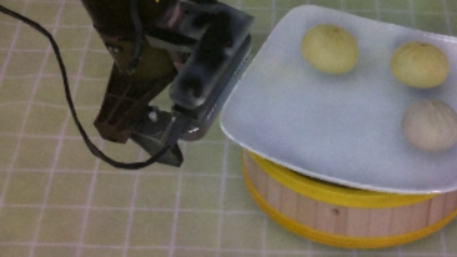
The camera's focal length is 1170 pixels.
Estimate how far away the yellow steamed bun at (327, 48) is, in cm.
108.8
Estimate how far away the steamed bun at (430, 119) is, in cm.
101.5
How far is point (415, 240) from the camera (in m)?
1.024
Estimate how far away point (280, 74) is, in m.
1.094
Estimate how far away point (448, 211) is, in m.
1.031
